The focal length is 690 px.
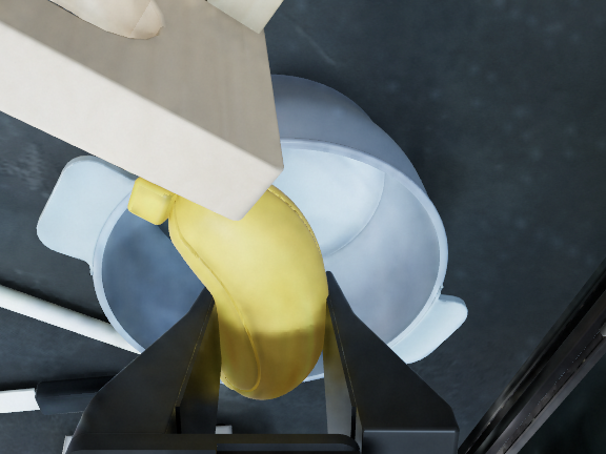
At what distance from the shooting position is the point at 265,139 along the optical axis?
4.66 inches

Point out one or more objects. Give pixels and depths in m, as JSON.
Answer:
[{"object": "black utensil", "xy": [72, 401], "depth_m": 0.341}]

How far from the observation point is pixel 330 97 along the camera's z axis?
0.771ft

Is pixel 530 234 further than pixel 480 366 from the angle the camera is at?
No

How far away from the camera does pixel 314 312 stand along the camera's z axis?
0.635 feet

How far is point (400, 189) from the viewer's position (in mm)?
264

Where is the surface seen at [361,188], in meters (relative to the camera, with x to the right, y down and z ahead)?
(0.024, -0.016, 0.279)

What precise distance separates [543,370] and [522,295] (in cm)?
4.9

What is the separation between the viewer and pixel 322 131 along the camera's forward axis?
204 millimetres

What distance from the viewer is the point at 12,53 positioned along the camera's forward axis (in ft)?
0.312

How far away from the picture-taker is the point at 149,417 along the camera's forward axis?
14.6 cm

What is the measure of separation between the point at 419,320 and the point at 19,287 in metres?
0.174

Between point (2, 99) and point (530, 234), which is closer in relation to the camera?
point (2, 99)

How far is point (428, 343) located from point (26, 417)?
22.7 cm

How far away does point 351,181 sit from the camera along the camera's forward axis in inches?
10.86

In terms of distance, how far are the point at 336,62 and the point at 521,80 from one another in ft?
0.230

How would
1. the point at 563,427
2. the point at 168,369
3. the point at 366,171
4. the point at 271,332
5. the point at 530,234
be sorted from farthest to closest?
the point at 563,427 > the point at 530,234 > the point at 366,171 > the point at 271,332 > the point at 168,369

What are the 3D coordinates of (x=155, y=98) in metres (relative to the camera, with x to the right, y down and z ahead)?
(-0.023, -0.020, 0.105)
